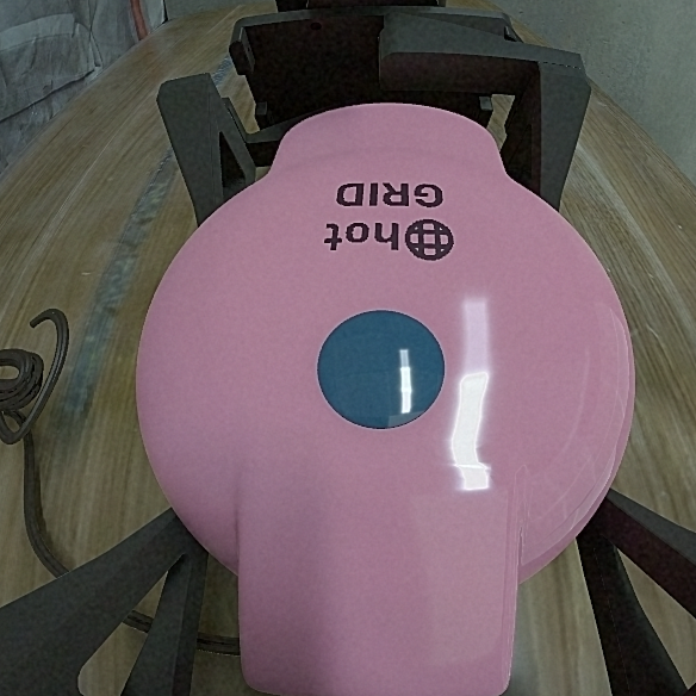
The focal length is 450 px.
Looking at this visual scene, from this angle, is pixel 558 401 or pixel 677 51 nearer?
pixel 558 401

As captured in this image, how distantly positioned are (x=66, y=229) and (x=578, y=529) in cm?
38.3

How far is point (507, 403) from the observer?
72 mm

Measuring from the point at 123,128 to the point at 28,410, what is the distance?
1.146 feet

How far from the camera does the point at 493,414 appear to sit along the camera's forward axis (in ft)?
0.23

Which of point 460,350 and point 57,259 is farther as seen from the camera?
point 57,259

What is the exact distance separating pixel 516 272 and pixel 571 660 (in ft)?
0.49

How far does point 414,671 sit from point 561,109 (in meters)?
0.15

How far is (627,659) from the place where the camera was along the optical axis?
0.224 feet

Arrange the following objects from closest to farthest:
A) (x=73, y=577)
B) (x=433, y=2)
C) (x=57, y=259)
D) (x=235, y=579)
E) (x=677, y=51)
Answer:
(x=73, y=577) < (x=433, y=2) < (x=235, y=579) < (x=57, y=259) < (x=677, y=51)

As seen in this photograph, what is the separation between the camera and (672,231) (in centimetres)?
26.9

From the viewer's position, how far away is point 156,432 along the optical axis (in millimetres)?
83

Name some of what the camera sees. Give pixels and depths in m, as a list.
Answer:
- pink mini sandwich press (412, 354): 0.075 m

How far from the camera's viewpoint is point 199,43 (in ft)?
2.00

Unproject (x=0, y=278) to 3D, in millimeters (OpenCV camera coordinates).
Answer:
(-278, -58, 284)

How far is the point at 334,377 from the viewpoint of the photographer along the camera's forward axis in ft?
0.24

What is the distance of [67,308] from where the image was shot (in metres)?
0.26

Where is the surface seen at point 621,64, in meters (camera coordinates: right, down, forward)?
(0.705, -0.768, 0.879)
